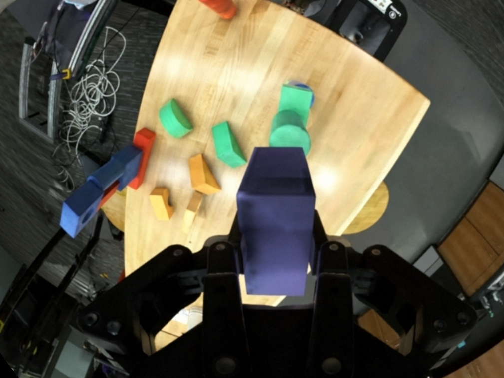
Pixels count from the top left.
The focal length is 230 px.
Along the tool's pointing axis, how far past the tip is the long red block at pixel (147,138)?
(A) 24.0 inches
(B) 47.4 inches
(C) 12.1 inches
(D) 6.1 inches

C

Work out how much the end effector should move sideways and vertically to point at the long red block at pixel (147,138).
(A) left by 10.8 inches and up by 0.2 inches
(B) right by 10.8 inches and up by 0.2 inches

A

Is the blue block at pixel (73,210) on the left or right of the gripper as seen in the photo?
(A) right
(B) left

B

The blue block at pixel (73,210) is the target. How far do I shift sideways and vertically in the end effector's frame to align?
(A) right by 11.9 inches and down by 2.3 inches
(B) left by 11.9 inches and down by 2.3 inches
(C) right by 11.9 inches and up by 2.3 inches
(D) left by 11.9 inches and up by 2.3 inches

B

